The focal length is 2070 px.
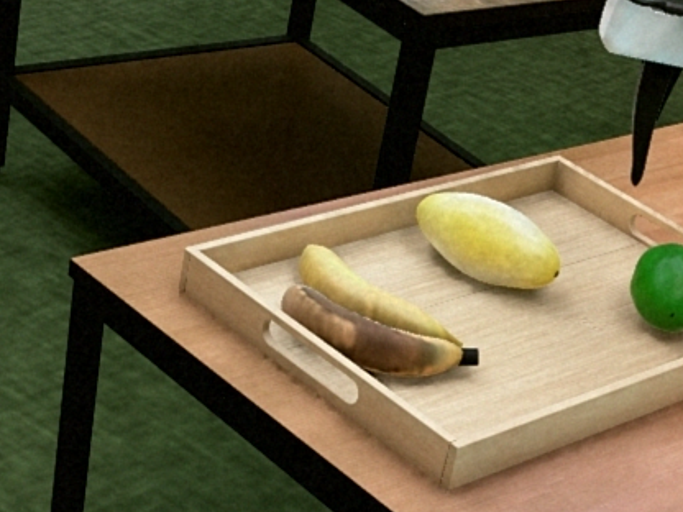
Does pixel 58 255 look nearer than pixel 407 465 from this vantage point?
No

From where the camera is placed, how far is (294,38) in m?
2.882

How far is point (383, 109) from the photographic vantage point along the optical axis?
2728mm

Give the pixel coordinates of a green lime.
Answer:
(662,274)

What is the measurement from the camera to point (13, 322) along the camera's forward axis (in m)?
2.389

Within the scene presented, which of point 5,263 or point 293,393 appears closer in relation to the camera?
point 293,393

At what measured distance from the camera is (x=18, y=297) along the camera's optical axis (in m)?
2.440

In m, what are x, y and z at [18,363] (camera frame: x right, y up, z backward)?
(-0.360, -0.120, -2.313)

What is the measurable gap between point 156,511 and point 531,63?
1.495 m

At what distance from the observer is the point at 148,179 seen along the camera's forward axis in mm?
2432

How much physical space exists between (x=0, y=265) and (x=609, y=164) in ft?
2.881

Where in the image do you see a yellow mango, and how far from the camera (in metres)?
[468,233], 1.638 metres

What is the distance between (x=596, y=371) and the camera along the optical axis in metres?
1.567

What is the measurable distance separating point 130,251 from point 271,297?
0.124 m

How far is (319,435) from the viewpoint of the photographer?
4.702 ft

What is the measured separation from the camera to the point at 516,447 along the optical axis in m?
1.431

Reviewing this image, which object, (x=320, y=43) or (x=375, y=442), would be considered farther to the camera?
(x=320, y=43)

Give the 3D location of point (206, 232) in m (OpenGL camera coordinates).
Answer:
(-0.109, 0.019, -1.670)

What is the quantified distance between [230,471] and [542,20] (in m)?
0.586
